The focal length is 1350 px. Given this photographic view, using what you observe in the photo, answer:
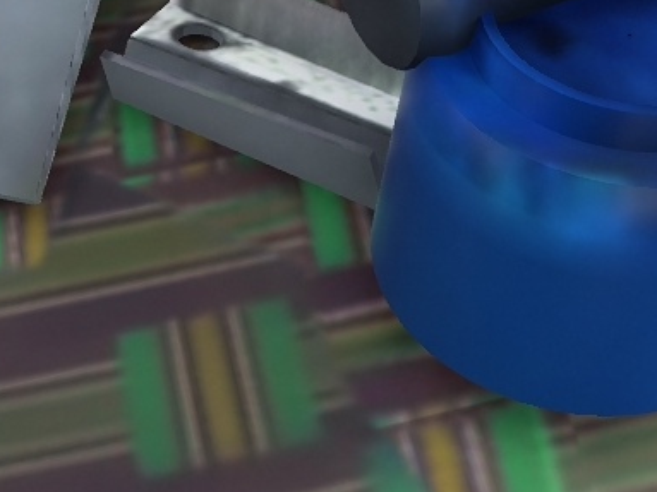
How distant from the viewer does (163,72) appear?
0.261 m

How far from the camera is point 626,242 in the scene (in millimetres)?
196

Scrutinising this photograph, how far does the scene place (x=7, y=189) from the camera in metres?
0.254

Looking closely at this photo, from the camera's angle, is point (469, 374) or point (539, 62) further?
point (469, 374)

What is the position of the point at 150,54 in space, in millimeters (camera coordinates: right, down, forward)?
(-37, -39, 275)

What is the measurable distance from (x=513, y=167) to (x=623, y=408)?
4.9cm

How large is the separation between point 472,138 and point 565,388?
45mm

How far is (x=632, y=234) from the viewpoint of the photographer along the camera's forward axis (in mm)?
195

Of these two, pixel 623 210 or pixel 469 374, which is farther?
pixel 469 374

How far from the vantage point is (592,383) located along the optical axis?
216 mm

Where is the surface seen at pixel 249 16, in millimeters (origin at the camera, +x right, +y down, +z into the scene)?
(-17, -48, 281)

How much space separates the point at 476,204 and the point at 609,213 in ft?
0.066

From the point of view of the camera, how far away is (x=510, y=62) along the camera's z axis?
19.7 centimetres

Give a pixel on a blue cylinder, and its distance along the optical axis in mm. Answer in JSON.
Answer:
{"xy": [628, 182], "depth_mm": 192}

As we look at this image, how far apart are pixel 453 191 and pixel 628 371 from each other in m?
0.040

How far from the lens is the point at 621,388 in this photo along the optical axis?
0.216 meters

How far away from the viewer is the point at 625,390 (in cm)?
21.7
